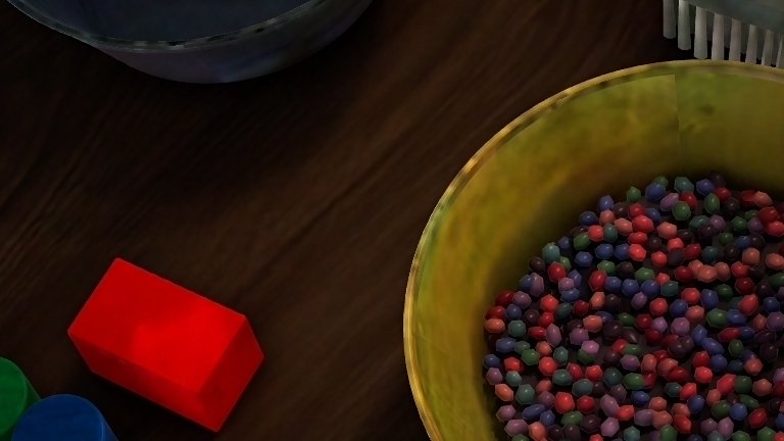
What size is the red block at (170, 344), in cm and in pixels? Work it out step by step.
Actual span ≈ 6.0 cm
Opposite edges: (85, 303), (248, 382)
Apparent span = √((248 − 85)² + (382 − 303)²) = 181 px
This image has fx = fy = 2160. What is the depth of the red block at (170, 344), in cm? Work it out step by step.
Depth = focal length × actual span ÷ apparent span = 2160 × 6.0 ÷ 181 = 71.6 cm
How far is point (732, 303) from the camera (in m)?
0.679
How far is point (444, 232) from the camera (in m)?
0.672
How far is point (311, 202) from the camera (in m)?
0.755
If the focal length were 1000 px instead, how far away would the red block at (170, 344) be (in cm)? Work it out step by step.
Depth = focal length × actual span ÷ apparent span = 1000 × 6.0 ÷ 181 = 33.1 cm
